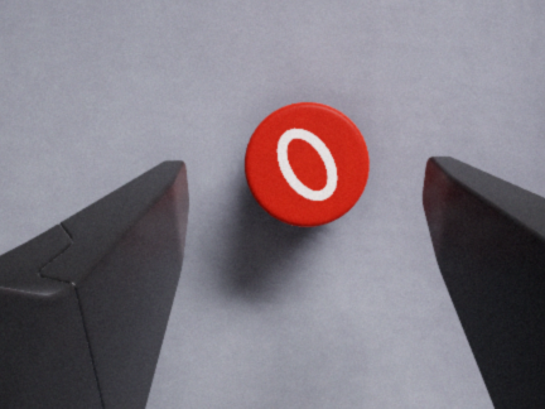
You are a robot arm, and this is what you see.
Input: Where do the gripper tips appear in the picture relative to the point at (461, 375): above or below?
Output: The gripper tips appear above the point at (461, 375) in the picture.
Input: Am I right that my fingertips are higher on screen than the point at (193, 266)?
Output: Yes.
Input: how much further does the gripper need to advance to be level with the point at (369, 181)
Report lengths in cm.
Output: I'd say 4 cm.
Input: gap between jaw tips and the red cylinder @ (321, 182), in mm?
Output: Distance is 14 mm.
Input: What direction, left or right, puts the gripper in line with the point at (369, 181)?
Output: From what I can see, right.
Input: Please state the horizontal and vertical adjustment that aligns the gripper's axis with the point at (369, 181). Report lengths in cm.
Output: Move 2 cm right and 2 cm down.
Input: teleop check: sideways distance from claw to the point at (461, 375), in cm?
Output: Just about 5 cm right.
